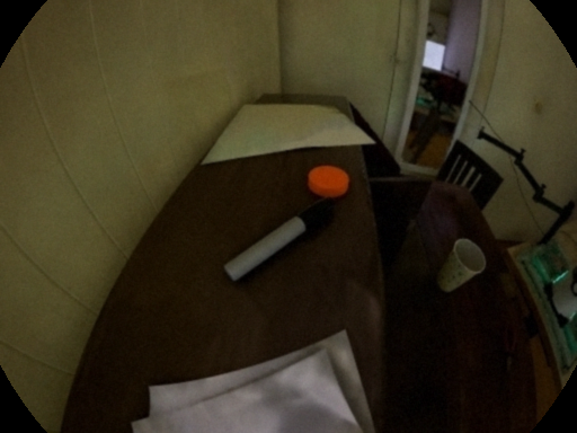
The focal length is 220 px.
Operator: How far do you reckon the point at (240,389) is from the patterned paper cup at pixel (472,258)? [millimeters]
Robot: About 525 mm.
Operator: How far is the point at (240,389) from me, looking through this camera? [millimeters]
Robot: About 122 mm.
Operator: Check which of the patterned paper cup at pixel (472,258) and the chair at pixel (495,180) is farther from the camera.
Robot: The chair.
Operator: Let me check the distance from the white paper sheet at pixel (325,122) to the grey marker at pixel (241,266). [millimeters]
Robot: About 377 mm.
Operator: Is the grey marker at pixel (241,266) located more distant from the camera compared to the white paper sheet at pixel (325,122)? (yes/no)
Robot: No.
